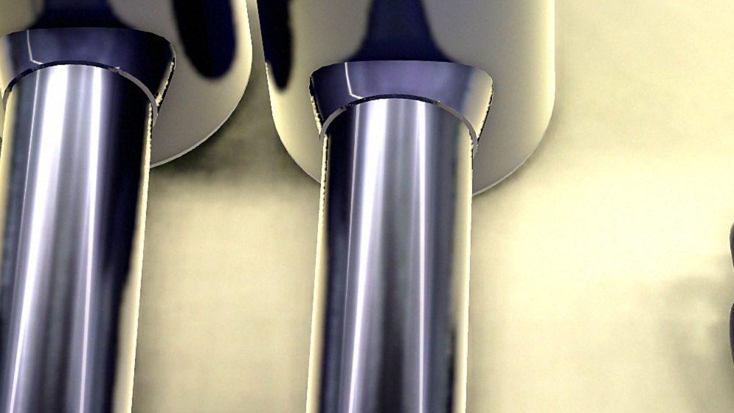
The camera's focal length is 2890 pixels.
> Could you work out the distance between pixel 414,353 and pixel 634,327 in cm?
7.8
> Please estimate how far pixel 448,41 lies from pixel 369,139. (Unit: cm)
2.8
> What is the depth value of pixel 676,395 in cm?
64.6
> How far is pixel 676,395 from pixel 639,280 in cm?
3.5
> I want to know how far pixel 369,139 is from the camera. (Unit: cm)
63.3
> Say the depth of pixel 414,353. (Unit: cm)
60.1
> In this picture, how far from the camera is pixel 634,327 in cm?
66.1
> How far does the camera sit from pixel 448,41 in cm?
63.8
